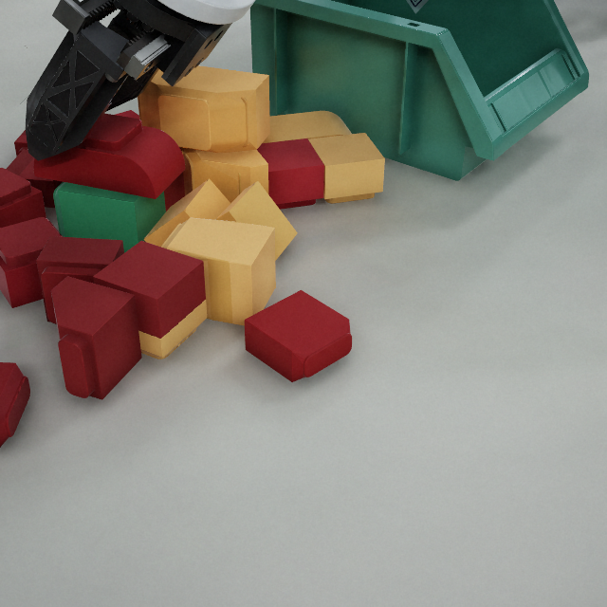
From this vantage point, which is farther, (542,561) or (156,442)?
(156,442)

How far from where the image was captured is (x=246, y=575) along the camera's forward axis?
306 mm

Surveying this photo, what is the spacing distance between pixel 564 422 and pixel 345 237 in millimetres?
154

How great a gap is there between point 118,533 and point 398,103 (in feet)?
0.964

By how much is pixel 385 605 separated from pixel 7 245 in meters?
0.230

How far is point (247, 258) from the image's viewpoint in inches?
15.68

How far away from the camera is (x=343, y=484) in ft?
1.109

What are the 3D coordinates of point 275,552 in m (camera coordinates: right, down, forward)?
(-0.009, 0.080, 0.313)

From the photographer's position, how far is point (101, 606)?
296 millimetres

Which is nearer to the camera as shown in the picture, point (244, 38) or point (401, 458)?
point (401, 458)

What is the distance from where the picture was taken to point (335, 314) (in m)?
0.394

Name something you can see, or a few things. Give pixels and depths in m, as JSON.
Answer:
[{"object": "yellow block", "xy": [356, 173], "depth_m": 0.489}, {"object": "red block", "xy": [307, 329], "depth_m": 0.385}]

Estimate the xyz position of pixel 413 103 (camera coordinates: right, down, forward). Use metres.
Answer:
(0.059, -0.106, 0.514)

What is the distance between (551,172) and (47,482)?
32.5cm

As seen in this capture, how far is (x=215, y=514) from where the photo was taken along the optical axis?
32.6 centimetres

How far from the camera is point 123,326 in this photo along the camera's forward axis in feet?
1.226

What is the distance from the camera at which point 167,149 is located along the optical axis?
44.8 cm

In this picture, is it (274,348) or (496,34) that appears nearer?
(274,348)
